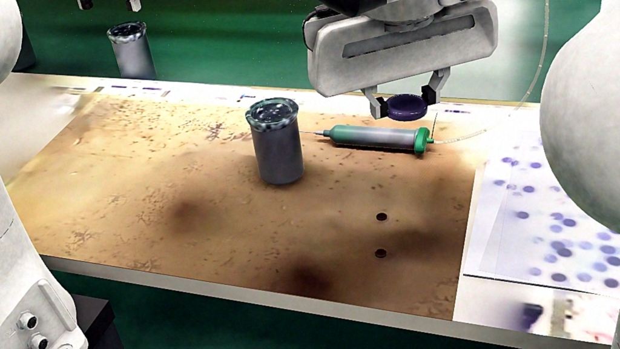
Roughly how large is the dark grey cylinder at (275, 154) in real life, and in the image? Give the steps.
Actual span ≈ 11.1 cm
Edge pixels: (270, 98), (279, 185)
Span in the image = √((279 − 270)² + (185 − 98)²) = 87 px
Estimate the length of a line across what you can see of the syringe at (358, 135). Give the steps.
Actual span ≈ 14.1 cm
Edge pixels: (314, 133), (415, 139)
Span in the image = √((415 − 314)² + (139 − 133)²) = 101 px
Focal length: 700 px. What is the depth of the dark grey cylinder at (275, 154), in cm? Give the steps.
Distance from the camera = focal length × actual span ÷ span in the image = 700 × 11.1 ÷ 87 = 89.3 cm
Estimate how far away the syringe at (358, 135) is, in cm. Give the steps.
Distance from the camera = focal length × actual span ÷ span in the image = 700 × 14.1 ÷ 101 = 97.7 cm
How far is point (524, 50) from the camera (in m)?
1.165
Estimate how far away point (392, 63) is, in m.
0.708
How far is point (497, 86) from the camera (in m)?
1.079
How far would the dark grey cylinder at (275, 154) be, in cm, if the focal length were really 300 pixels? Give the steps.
Distance from the camera = focal length × actual span ÷ span in the image = 300 × 11.1 ÷ 87 = 38.3 cm
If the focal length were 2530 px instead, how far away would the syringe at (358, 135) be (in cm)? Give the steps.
Distance from the camera = focal length × actual span ÷ span in the image = 2530 × 14.1 ÷ 101 = 353.2 cm
